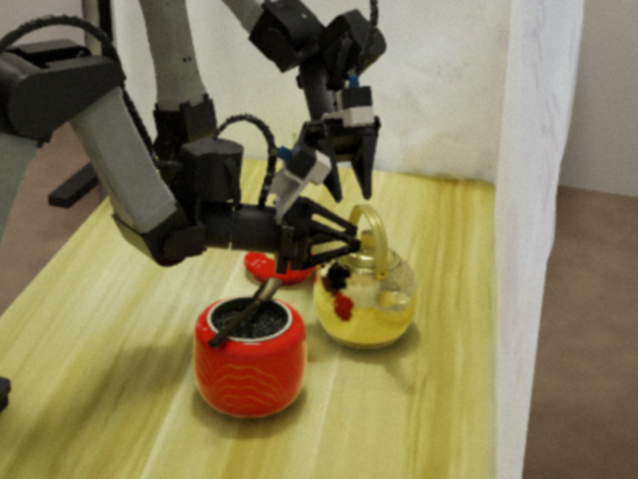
Identify the one closer to the camera: the spot at pixel (198, 136) or the black tea scoop at (275, 283). the black tea scoop at (275, 283)
How far does the camera sit from the gold teapot at (360, 318)? 125 centimeters
Estimate the distance that separates the spot at pixel (631, 404) and the gold teapot at (360, 318). 138 centimeters
How far does the camera sit from the red tea caddy at (236, 380)? 113 centimeters
Is the spot at pixel (446, 478) nearer to the camera than the spot at pixel (631, 404), or the other way round? the spot at pixel (446, 478)
Please compare the spot at pixel (526, 46) and the spot at pixel (264, 254) and say which is nearer to the camera. the spot at pixel (526, 46)
